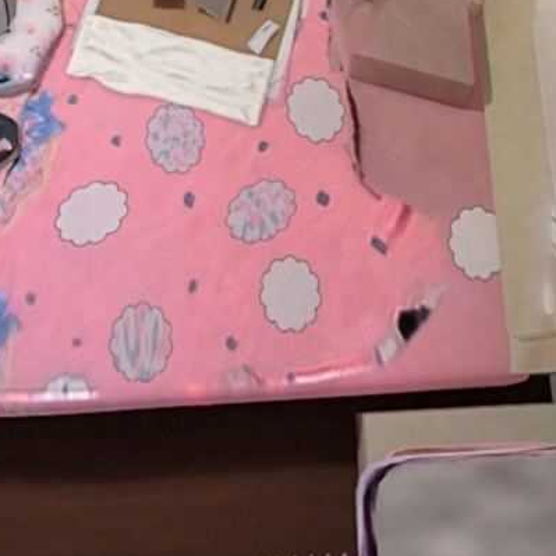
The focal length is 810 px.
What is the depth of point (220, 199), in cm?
239.7
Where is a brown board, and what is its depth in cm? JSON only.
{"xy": [160, 0], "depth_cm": 255.0}
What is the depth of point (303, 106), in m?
2.50
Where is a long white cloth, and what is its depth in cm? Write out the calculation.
Position in the image: (148, 74)
Edges: (76, 43), (265, 95)
Size in the image = sqrt((265 - 76)^2 + (95 - 43)^2) = 196 px
Real size ≈ 60.1 cm
Distance from the camera = focal length * real size / size in the image = 810 * 60.1 / 196 = 248.4 cm
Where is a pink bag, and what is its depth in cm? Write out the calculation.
Position in the image: (420, 27)
Edges: (327, 10), (472, 50)
Size in the image = sqrt((472 - 327)^2 + (50 - 10)^2) = 150 px
Real size ≈ 45.6 cm
Distance from the camera = focal length * real size / size in the image = 810 * 45.6 / 150 = 246.2 cm
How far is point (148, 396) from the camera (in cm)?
222.1
